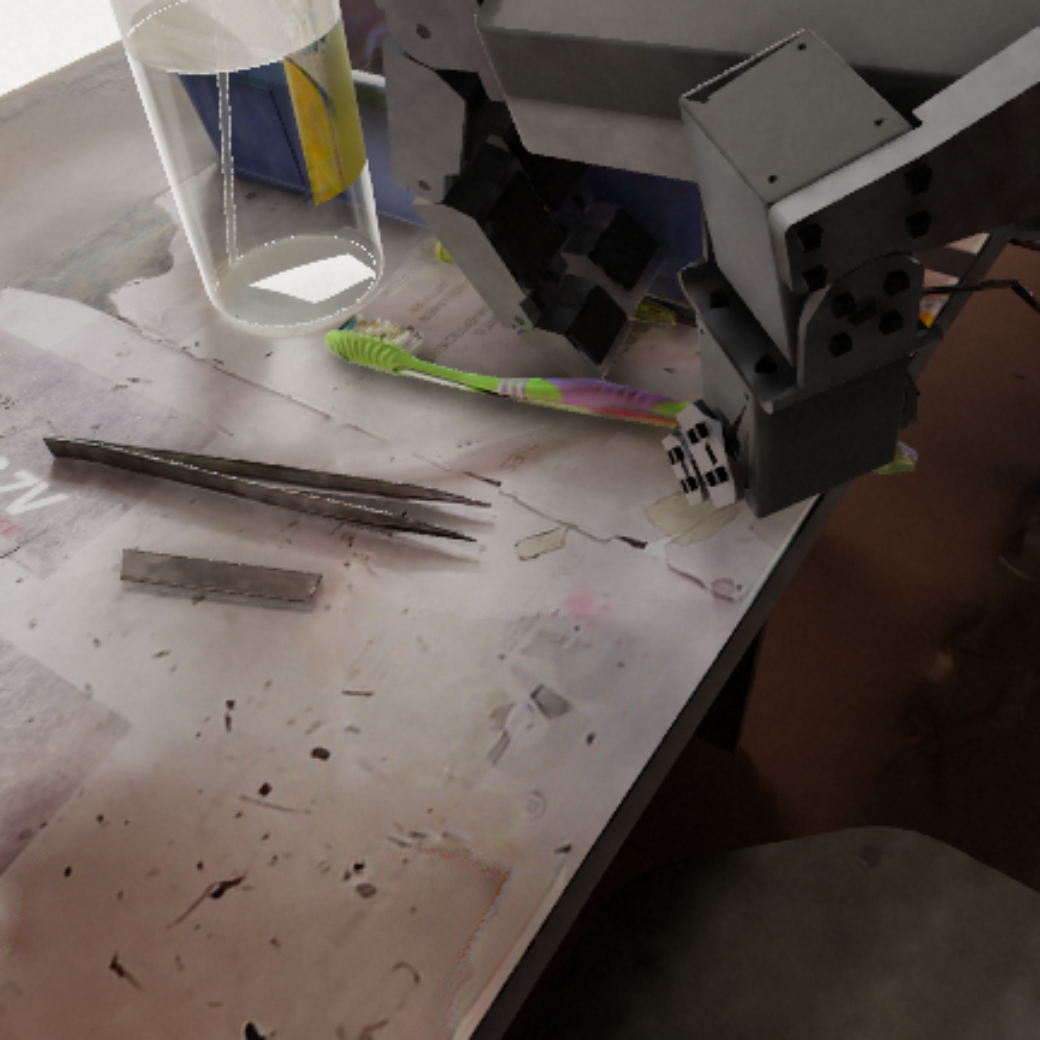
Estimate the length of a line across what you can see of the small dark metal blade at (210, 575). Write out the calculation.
Actual size ≈ 5.9 cm
Endpoints: (123, 564), (317, 589)
Apparent size = √((317 − 123)² + (589 − 564)²) = 196 px
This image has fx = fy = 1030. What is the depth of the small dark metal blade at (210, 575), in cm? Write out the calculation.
Distance from the camera = focal length × actual size / apparent size = 1030 × 5.9 / 196 = 31.0 cm
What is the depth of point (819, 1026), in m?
0.56
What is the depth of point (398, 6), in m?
0.23
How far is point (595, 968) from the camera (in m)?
0.58
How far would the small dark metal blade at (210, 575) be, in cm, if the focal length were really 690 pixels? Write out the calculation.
Distance from the camera = focal length × actual size / apparent size = 690 × 5.9 / 196 = 20.8 cm
